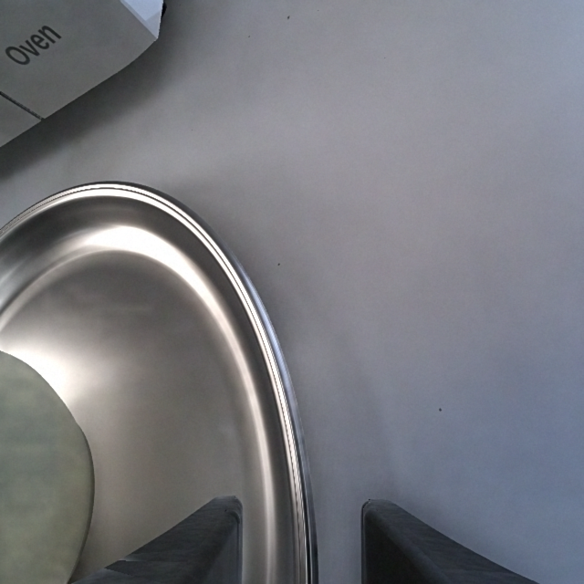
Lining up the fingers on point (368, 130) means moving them 0.02m to the right and 0.10m up.
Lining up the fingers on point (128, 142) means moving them 0.08m to the left and 0.13m up.
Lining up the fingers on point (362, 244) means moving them 0.02m to the right and 0.07m up.
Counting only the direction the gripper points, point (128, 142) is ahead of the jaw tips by 0.11m.
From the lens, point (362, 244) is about 0.12m away.
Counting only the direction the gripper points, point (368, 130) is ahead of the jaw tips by 0.04m.
